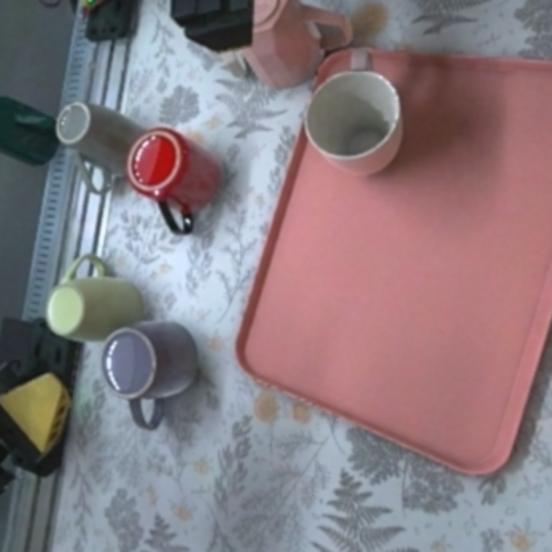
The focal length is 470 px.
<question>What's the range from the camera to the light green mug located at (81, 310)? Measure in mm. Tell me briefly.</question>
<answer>It's 499 millimeters away.</answer>
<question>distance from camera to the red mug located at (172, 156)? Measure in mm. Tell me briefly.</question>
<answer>I'd estimate 501 millimeters.</answer>
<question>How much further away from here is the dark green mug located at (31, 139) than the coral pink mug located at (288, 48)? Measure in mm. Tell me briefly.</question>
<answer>About 128 millimeters further away.</answer>
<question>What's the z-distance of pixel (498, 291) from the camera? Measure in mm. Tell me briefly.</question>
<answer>Looks like 478 millimeters.</answer>
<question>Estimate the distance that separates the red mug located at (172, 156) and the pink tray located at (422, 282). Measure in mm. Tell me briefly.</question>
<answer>They're about 287 millimeters apart.</answer>
